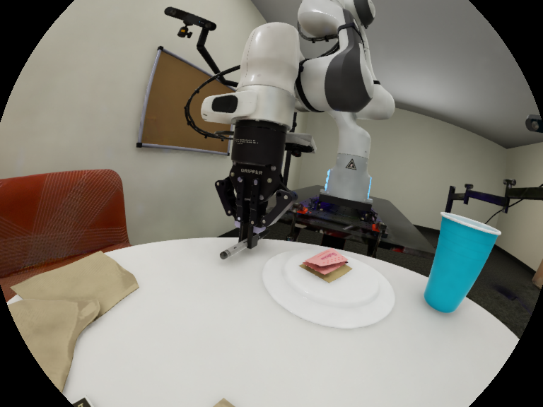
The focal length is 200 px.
What is the depth value of the pink packet at (x=336, y=257), in centimetres? Tell me briefly.
Roughly 25 cm.

Estimate depth: the spot at (x=364, y=229). In centimetres, please. Tell me briefly.
48 cm from the camera.

What's the spatial distance between the pink packet at (x=336, y=257) and the brown napkin at (x=100, y=273), in centimetres? Tell me briefly.
approx 30 cm

Which sits closer to the camera, the spot at (x=337, y=15) or the blue cup at (x=473, y=238), in this frame? Tell me briefly.
I'd say the blue cup at (x=473, y=238).

Next, the distance between the white plate at (x=334, y=302) and the blue cup at (x=473, y=238). In centimetres, please. Tell me briefly.
Estimated: 17 cm.

For the spot at (x=259, y=172) and the white plate at (x=334, y=302), whose distance to the camera is larger? Tell me briefly.
The spot at (x=259, y=172), by depth.

How far does the camera sit from the spot at (x=203, y=339), in centimetres? Tell me briefly.
12 cm or so.

closer to camera: the spot at (x=384, y=286) or the brown napkin at (x=100, y=273)? Tell me briefly.
The brown napkin at (x=100, y=273) is closest.

